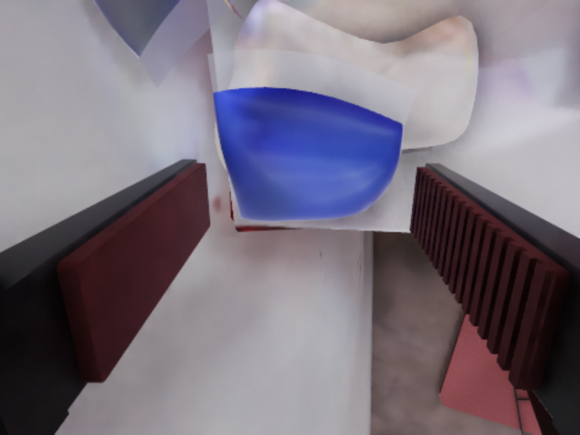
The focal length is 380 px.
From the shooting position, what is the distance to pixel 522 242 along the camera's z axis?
0.200 ft

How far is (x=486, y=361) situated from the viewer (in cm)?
92.1

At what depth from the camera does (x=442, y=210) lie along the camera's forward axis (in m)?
0.092

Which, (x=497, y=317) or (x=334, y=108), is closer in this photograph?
(x=497, y=317)

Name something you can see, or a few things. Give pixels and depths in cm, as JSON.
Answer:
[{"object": "blue bag", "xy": [264, 103], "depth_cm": 10.4}]

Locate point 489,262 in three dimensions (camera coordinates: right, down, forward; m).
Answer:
(0.038, 0.008, 0.069)

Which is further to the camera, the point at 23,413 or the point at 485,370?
the point at 485,370

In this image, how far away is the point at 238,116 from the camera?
10.3 cm

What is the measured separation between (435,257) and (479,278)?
0.025 m

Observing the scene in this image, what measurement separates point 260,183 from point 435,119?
0.189ft

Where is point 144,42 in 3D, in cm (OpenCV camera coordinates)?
(-4.2, -5.1, 11.2)

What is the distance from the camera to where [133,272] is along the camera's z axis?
0.071m

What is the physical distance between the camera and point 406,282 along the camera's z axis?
0.957 m

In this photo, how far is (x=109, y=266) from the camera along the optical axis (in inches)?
2.46

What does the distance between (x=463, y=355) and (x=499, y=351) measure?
101.3 centimetres

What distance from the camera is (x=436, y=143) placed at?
127 millimetres

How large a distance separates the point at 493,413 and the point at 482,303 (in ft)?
3.688

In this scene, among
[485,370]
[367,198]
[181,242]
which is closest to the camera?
[181,242]
